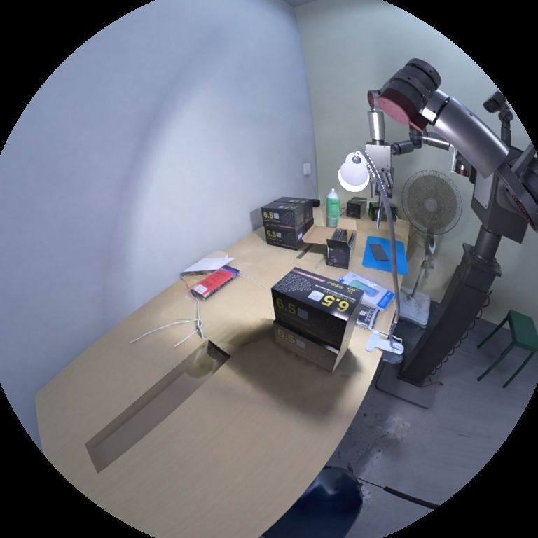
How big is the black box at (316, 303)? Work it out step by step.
Real size ~ 19.1 cm
Opposite edges: (274, 284), (356, 322)
Apparent size = sqrt((356 - 274)**2 + (322 - 284)**2) = 90 px
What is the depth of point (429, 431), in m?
0.615
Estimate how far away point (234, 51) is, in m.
0.599
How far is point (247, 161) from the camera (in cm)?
96.9
